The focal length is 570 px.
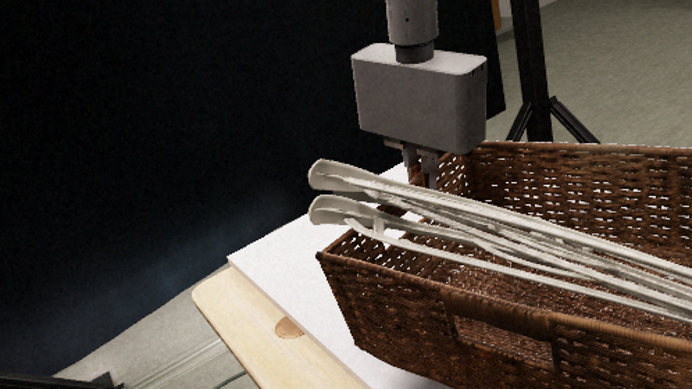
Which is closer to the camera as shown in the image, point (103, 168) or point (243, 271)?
point (243, 271)

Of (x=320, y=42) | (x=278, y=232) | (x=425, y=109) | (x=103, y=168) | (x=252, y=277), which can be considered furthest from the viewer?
(x=320, y=42)

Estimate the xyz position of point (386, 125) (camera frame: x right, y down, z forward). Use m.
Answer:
(0.042, -0.072, 0.614)

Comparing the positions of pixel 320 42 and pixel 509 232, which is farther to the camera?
pixel 320 42

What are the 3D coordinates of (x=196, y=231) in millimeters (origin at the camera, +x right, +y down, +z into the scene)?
(-589, 145, 2202)

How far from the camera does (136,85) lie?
196.2 cm

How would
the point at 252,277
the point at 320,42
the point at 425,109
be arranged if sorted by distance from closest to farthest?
the point at 425,109
the point at 252,277
the point at 320,42

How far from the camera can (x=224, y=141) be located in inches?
89.53

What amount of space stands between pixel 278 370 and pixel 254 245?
32.6cm

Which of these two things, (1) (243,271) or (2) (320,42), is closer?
(1) (243,271)

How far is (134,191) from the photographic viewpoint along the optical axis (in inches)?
80.20

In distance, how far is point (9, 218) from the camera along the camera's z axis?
1.75m

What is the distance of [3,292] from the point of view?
69.75 inches

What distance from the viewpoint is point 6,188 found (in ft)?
5.66

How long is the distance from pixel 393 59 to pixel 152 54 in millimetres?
1628

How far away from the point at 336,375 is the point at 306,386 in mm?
39

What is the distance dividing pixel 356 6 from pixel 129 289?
1474 mm

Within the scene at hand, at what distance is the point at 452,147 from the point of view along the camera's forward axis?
569 mm

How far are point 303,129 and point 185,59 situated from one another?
1.935ft

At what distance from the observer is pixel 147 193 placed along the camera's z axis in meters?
2.07

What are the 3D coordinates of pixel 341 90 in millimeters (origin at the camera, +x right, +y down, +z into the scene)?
(-26, -442, 2481)

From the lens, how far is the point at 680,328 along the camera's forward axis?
1.656ft

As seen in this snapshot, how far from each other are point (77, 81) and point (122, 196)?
1.377ft
